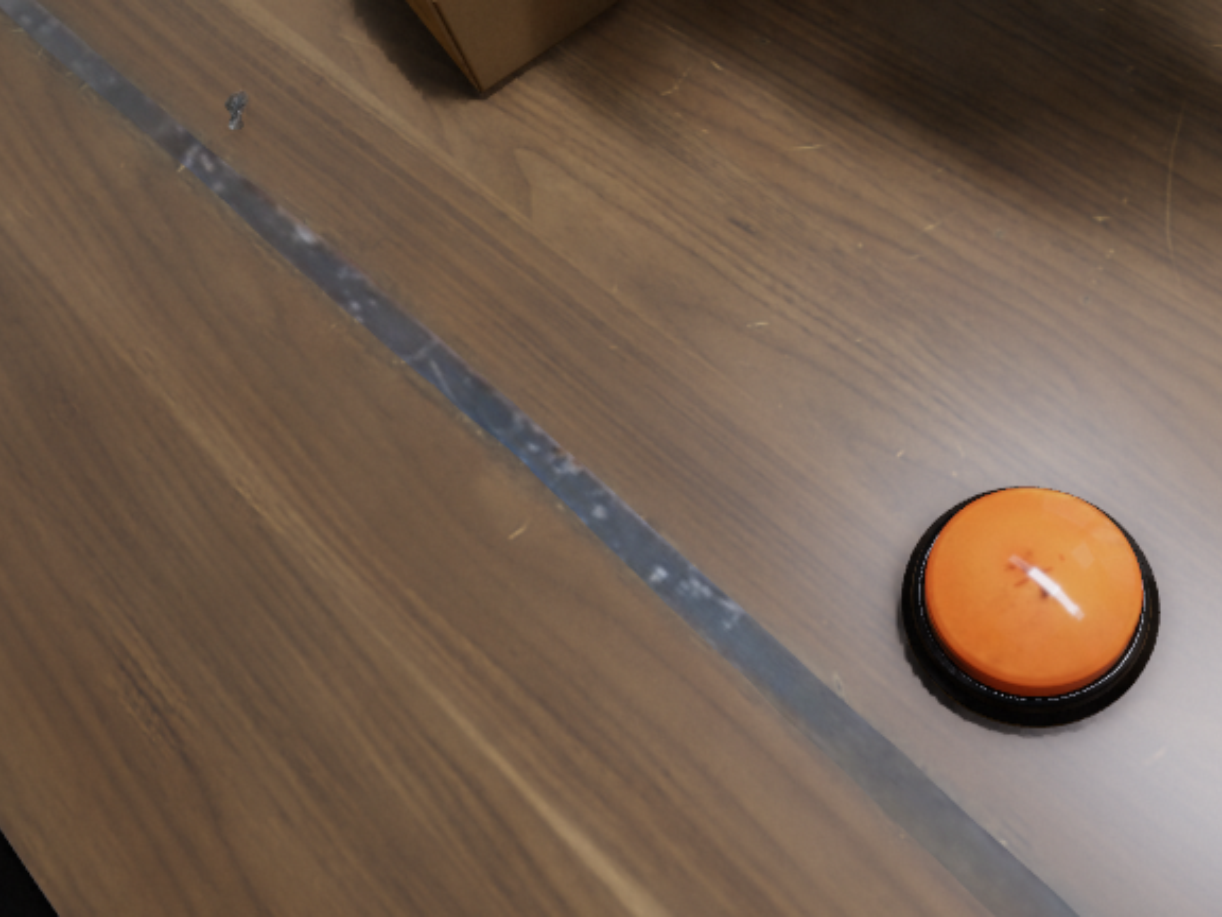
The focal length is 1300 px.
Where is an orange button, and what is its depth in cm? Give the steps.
Pixel: (1070, 606)
Edge pixels: (902, 607), (1160, 607)
Span in pixels = 1160 − 902 = 258 px
Actual span ≈ 8.9 cm
Distance = focal length × actual span / span in pixels = 1300 × 8.9 / 258 = 44.8 cm
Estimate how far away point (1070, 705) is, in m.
0.45
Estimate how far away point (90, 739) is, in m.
0.55
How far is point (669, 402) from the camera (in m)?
0.54
